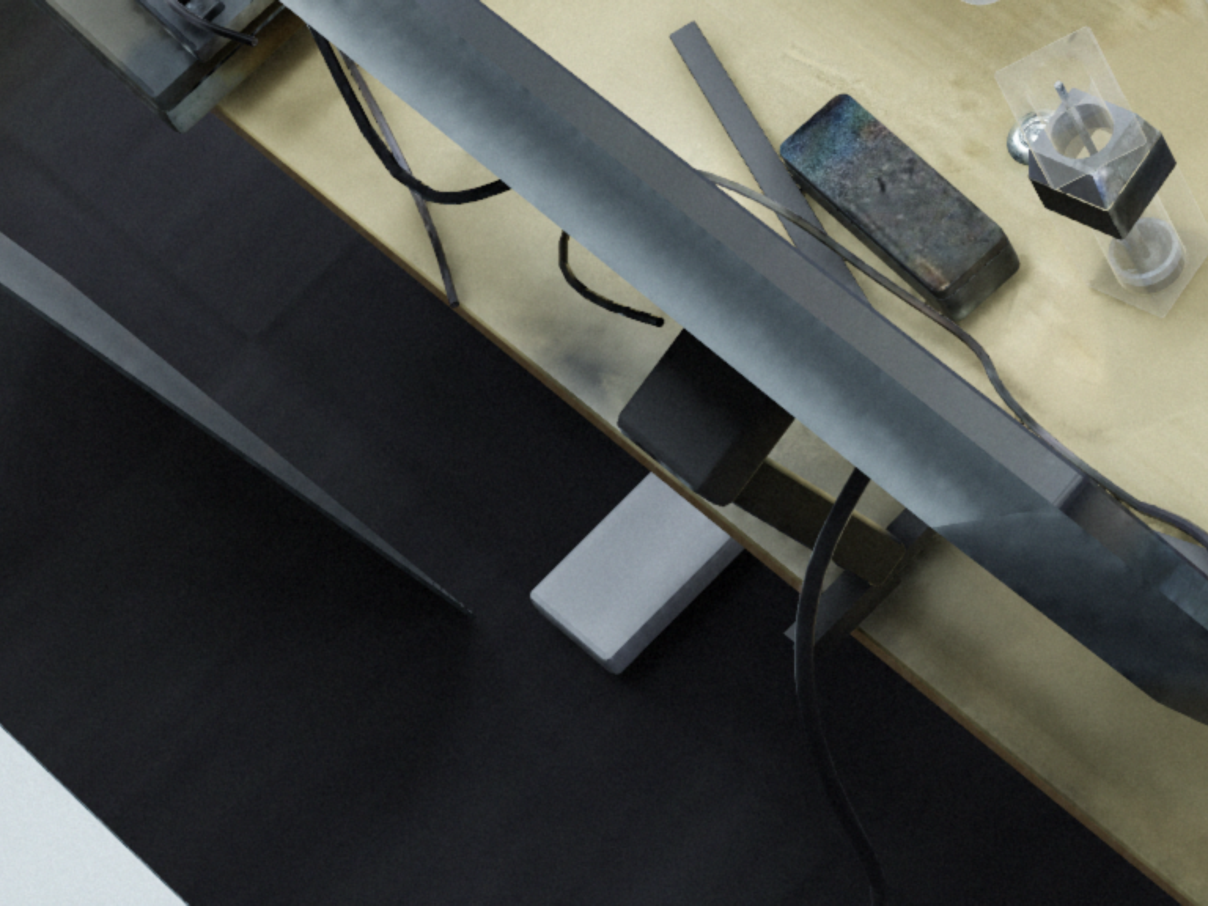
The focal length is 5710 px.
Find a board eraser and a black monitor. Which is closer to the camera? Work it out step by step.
Board eraser: pixel (955, 252), depth: about 262.2 cm
Black monitor: pixel (716, 274), depth: about 212.2 cm
Compare the depths: 212.2 < 262.2
Closer: black monitor
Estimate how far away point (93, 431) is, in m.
3.814
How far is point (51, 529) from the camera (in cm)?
378.3
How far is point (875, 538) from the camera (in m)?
2.540
